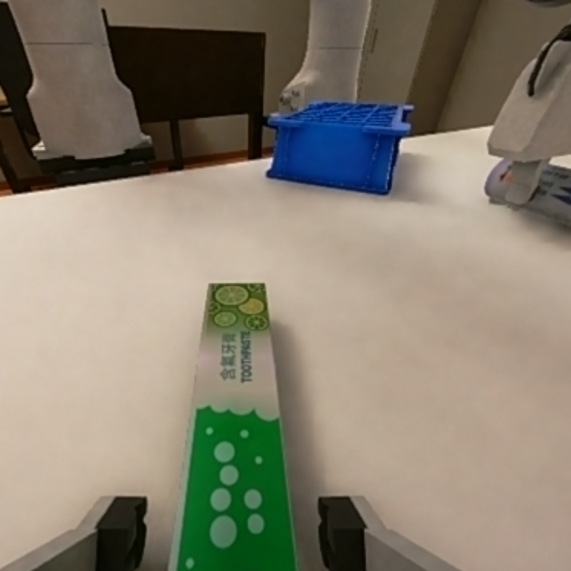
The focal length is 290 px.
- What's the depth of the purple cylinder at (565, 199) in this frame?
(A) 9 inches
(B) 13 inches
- (B)
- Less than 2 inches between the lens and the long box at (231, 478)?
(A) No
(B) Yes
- (A)
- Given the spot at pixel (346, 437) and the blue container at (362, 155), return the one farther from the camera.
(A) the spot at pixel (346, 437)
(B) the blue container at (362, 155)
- (B)
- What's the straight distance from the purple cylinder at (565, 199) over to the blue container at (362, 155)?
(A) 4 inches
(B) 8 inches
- (B)
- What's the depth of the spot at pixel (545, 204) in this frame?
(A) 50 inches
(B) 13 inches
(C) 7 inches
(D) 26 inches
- (B)
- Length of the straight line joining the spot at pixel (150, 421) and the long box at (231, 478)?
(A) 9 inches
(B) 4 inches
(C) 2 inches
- (C)
